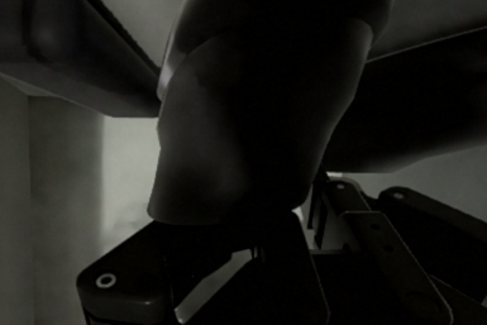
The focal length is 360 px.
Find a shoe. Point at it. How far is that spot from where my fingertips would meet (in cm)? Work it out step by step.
Where the fingertips would meet: at (284, 164), depth ≈ 17.0 cm
Shoe: at (300, 33), depth ≈ 7.2 cm
Ahead = object depth − fingertip depth = 7.2 − 17.0 = -9.8 cm
Right of the fingertips ≈ -1.5 cm
Down from the fingertips ≈ -1.6 cm
Total distance = √(ahead² + right² + down²) = √((-9.8)² + (-1.5)² + (-1.6)²) = 10.0 cm
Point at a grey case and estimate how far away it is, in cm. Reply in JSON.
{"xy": [6, 39], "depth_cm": 12.6}
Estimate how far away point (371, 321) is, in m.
0.080
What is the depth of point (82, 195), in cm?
37.7
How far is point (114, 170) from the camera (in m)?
0.381
